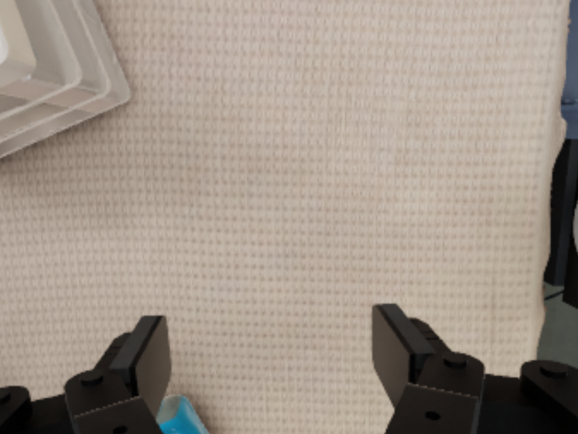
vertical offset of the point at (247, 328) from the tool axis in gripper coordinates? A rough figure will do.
Down by 13 cm
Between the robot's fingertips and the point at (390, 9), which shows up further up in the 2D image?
The point at (390, 9)
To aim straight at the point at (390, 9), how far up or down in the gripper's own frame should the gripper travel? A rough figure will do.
Up by 17 cm
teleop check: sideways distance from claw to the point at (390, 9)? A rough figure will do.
Right by 11 cm
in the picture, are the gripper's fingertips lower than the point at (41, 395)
No
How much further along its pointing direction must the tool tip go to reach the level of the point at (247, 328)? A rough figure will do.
Approximately 30 cm
